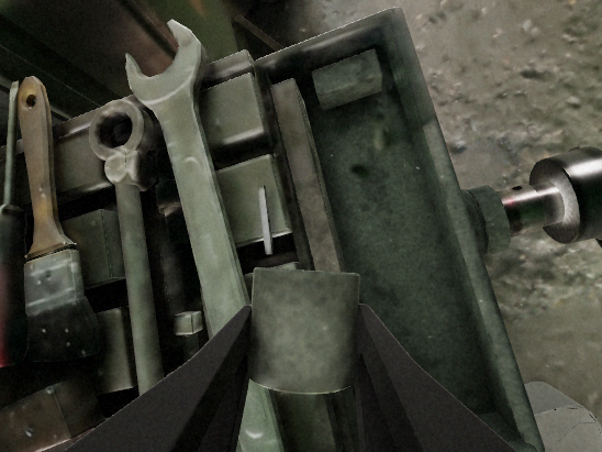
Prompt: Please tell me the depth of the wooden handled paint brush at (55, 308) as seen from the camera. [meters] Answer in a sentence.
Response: The wooden handled paint brush at (55, 308) sits 0.197 m from the camera.

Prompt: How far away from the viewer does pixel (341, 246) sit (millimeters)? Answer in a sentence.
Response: The depth of pixel (341, 246) is 220 mm.

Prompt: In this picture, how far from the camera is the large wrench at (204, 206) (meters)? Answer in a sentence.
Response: Relative to the camera, the large wrench at (204, 206) sits at a depth of 0.184 m.

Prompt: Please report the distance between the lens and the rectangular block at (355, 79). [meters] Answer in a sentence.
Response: The rectangular block at (355, 79) appears at a camera distance of 0.211 m.

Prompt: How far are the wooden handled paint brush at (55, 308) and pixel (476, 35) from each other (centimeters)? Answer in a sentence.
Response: The Euclidean distance from the wooden handled paint brush at (55, 308) to pixel (476, 35) measures 141.0 cm.

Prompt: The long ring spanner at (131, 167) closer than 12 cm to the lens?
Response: No

